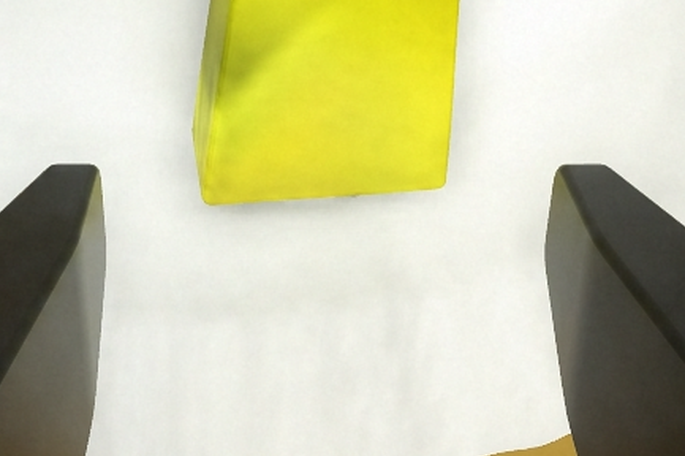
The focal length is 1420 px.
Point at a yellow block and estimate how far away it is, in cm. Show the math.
Location: (347, 72)
Edges: (200, 63), (455, 63)
Span in the image = 455 − 200 = 255 px
True span ≈ 2.7 cm
Depth = focal length × true span ÷ span in the image = 1420 × 2.7 ÷ 255 = 15.0 cm
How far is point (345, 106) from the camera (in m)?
0.139
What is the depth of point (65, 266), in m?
0.102
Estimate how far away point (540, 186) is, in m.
0.153
